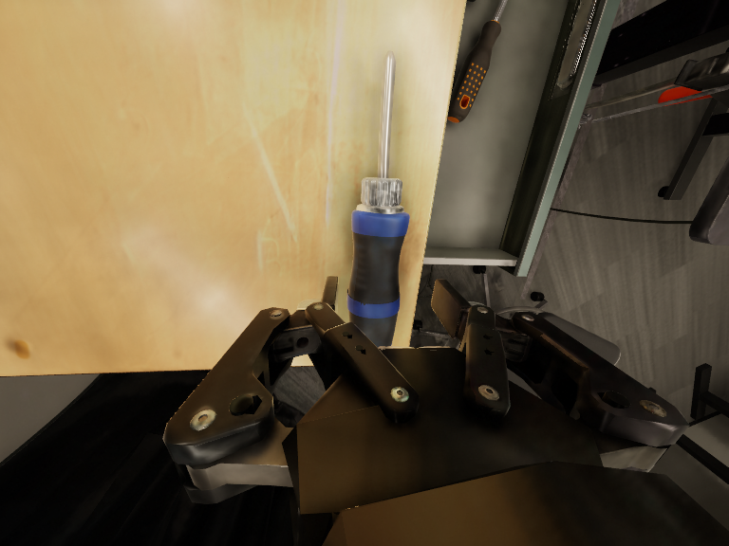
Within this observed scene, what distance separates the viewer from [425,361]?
0.279 feet

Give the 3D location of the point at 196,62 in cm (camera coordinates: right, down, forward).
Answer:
(-8.7, -11.0, 12.3)

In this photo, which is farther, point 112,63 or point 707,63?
point 707,63

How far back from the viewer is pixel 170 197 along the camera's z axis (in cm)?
14.5

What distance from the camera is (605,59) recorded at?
1.521ft

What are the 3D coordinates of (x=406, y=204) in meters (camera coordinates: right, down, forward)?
(0.029, -0.048, 0.163)

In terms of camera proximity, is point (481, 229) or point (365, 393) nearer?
point (365, 393)

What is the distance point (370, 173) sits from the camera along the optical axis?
0.153 m

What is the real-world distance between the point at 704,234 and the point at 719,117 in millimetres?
1354

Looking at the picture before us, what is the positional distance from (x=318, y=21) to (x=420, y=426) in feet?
0.606

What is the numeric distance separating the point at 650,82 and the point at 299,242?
5.291ft

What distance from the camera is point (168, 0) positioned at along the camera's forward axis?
113 mm

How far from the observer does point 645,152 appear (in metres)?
1.057

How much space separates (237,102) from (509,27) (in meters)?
0.374

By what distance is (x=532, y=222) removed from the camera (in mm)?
329

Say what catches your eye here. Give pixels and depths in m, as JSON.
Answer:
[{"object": "orange black dotted screwdriver", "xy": [458, 95], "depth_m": 0.298}]

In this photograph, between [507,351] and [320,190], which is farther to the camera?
[320,190]

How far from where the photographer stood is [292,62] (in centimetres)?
12.7
